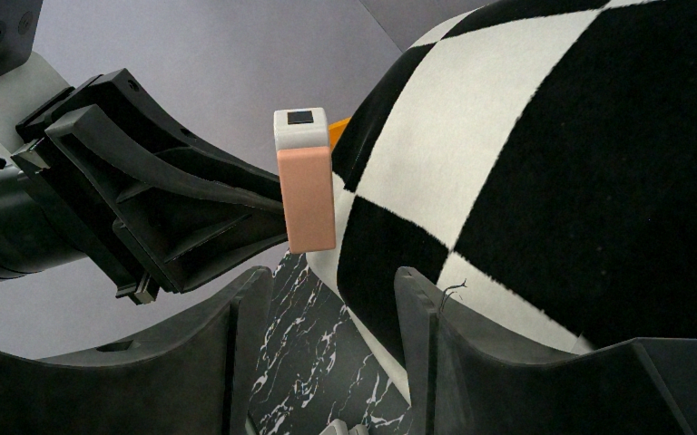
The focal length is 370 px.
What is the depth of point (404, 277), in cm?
12.8
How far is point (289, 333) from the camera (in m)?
0.565
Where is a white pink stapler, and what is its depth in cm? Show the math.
Location: (299, 145)
Edges: (298, 108), (314, 251)
Span in the image = sqrt((314 - 298)^2 + (251 - 108)^2) = 144 px
Physical span ≈ 7.1 cm
Depth = focal length * physical span / span in the image = 370 * 7.1 / 144 = 18.2 cm
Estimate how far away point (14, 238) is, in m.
0.174
